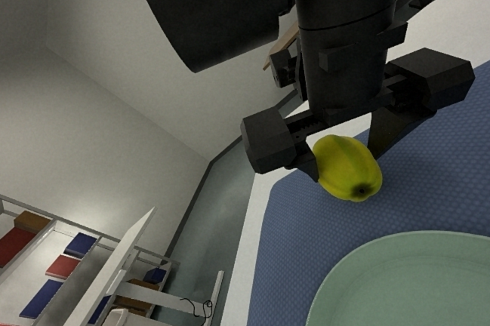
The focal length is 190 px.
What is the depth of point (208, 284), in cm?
178.8
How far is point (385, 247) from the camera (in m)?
0.170
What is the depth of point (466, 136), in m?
0.191
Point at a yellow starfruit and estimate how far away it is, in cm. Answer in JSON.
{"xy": [340, 172], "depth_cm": 18.7}
